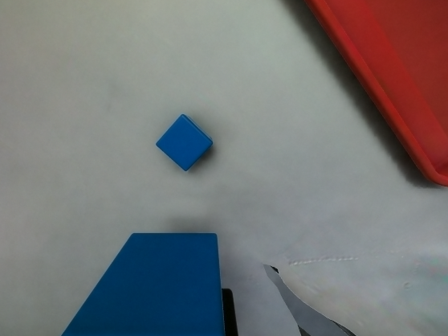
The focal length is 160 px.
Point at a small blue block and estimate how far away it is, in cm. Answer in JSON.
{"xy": [196, 142], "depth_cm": 11.3}
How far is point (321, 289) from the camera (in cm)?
16.6
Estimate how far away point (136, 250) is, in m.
0.081
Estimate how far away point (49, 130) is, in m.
0.140
